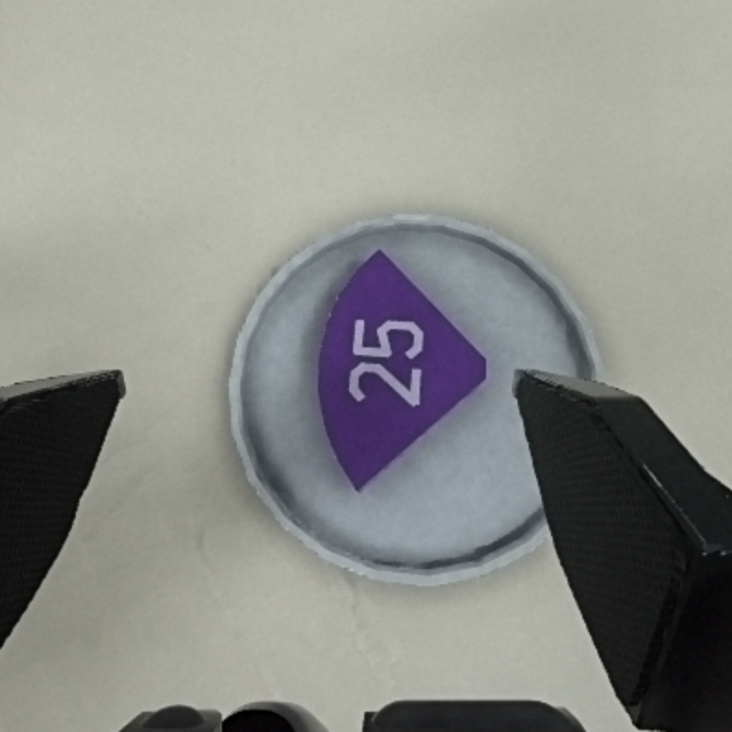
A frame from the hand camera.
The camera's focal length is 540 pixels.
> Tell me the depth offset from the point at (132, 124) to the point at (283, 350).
-3.2 cm.
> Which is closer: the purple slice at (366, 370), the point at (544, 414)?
The point at (544, 414).
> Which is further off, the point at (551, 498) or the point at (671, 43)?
The point at (671, 43).
